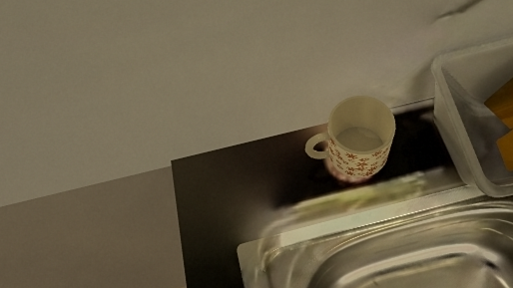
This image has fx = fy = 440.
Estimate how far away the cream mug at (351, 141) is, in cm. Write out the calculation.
Physical size: about 10.6 cm
Opposite edges: (337, 169), (374, 97)
Size in the image = sqrt((374 - 337)^2 + (169 - 97)^2) = 81 px
Depth = focal length * physical size / size in the image = 440 * 10.6 / 81 = 57.6 cm
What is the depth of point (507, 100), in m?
0.567
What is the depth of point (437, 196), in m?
0.555
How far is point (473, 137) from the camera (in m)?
0.579
